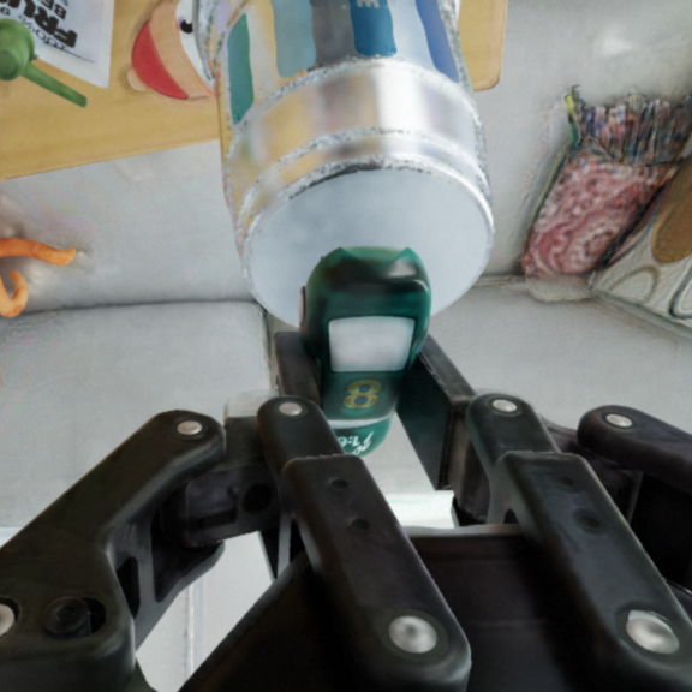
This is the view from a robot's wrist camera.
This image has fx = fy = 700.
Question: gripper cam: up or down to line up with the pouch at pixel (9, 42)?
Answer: up

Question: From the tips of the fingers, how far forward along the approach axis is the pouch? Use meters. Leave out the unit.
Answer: 0.128

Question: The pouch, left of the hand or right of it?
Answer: left

